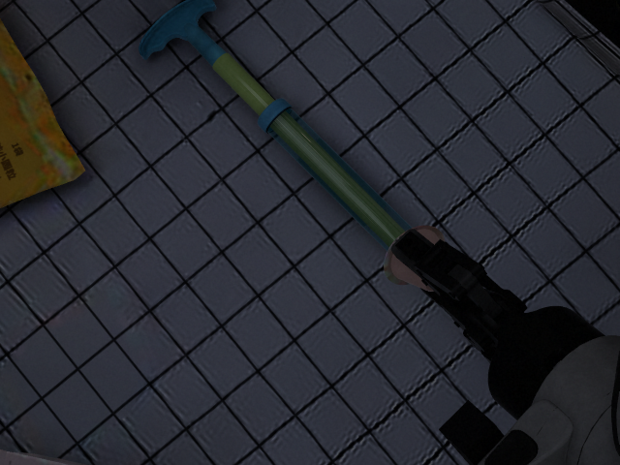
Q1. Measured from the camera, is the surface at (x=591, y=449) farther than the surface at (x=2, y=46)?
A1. Nope.

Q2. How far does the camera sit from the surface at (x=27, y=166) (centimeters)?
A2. Approx. 126 centimetres.

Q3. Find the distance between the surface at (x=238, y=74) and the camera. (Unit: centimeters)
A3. Approx. 126 centimetres.

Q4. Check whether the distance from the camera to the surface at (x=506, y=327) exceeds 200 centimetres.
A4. Nope.

